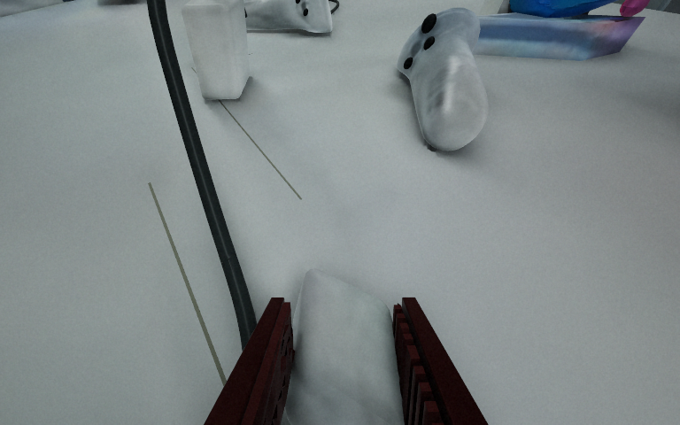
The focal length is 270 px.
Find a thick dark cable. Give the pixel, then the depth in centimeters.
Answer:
(174,91), 10.8 centimeters

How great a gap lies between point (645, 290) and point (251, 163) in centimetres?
19.8

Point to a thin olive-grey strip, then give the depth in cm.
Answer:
(212,348), 9.7 cm

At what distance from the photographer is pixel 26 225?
0.14m

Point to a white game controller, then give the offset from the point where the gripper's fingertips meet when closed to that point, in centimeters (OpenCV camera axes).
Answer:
(453,82), offset (6.8, -11.5, 8.1)

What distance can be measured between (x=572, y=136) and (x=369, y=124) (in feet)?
0.45

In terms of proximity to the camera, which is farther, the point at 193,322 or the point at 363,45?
the point at 363,45

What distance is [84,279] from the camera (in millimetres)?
117

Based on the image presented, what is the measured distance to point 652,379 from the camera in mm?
90

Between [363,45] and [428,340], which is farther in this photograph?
[363,45]

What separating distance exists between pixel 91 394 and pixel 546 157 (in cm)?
24.4

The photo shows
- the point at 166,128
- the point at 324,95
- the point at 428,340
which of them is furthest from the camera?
the point at 324,95

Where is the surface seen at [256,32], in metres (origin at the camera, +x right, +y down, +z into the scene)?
(-0.107, -0.230, 0.346)

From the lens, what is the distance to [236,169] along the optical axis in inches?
6.48

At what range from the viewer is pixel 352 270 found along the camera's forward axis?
0.12 meters

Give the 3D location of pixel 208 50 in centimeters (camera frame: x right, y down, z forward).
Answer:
(-9.3, -11.4, 19.1)

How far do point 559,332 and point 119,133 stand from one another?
0.27 meters

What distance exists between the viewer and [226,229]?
0.11m

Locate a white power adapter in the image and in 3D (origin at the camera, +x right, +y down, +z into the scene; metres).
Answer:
[212, 48], at (-0.089, -0.115, 0.190)

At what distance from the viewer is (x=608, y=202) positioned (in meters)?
0.14

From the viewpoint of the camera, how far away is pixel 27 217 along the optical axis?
14.1cm
